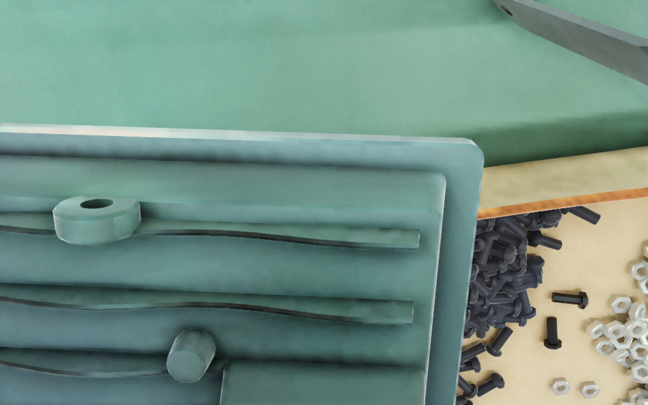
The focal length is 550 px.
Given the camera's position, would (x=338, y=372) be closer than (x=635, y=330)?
Yes

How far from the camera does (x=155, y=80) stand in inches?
7.23

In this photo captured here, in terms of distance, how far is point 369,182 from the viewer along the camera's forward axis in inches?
3.28

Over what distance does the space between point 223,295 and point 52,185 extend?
3.0cm

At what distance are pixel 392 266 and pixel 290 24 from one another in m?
0.119

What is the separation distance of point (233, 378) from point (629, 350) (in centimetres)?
18.5

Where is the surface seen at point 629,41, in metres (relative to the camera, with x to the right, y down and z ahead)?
(0.057, -0.030, 0.102)

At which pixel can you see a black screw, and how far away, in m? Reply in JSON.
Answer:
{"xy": [560, 297], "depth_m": 0.203}

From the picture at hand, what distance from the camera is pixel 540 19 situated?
14.0 centimetres

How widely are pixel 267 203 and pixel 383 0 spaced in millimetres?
117

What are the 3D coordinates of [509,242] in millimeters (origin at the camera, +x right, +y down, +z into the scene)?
(65, 14, 192)

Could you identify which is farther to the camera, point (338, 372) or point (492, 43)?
point (492, 43)

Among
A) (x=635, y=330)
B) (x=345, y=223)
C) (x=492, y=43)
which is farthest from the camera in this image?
(x=635, y=330)

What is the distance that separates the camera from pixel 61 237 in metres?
0.073

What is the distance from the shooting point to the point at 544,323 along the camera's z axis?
212 mm

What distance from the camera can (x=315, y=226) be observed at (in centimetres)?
7.8

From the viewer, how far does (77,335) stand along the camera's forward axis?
0.281 ft

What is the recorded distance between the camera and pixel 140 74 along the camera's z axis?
7.20 inches
